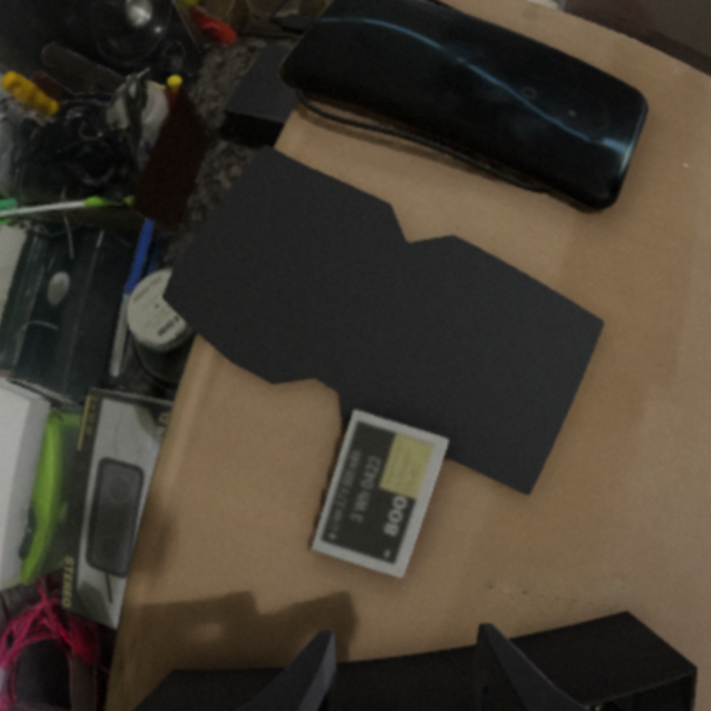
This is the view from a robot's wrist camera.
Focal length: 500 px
The camera sees the black phone located at 572,124 at a depth of 17.3 centimeters.
The camera sees the dark grey card located at 402,348 at a depth of 17.2 centimeters.
The camera sees pixel 533,355 at a depth of 16.7 centimeters.
The camera sees pixel 145,208 at a depth of 45.3 centimeters.
